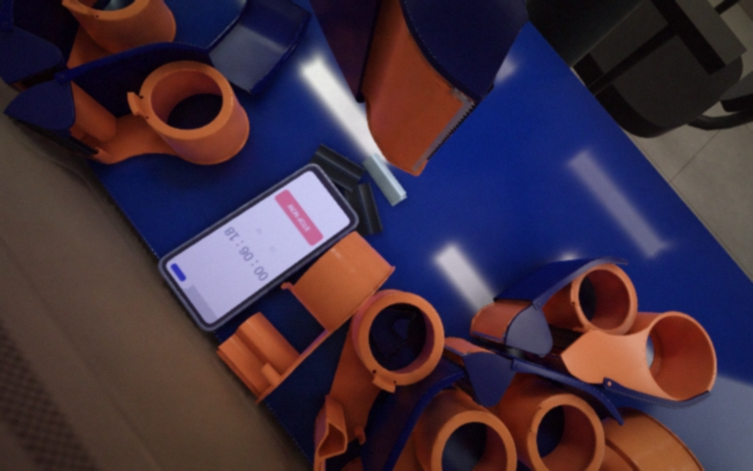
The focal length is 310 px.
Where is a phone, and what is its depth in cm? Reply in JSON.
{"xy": [252, 236], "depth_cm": 28.9}
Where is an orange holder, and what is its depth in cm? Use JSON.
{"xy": [132, 108], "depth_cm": 24.6}
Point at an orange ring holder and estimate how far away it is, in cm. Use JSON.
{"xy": [346, 263], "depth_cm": 23.3}
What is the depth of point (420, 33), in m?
0.087
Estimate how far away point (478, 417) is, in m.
0.254
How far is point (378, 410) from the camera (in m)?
0.287
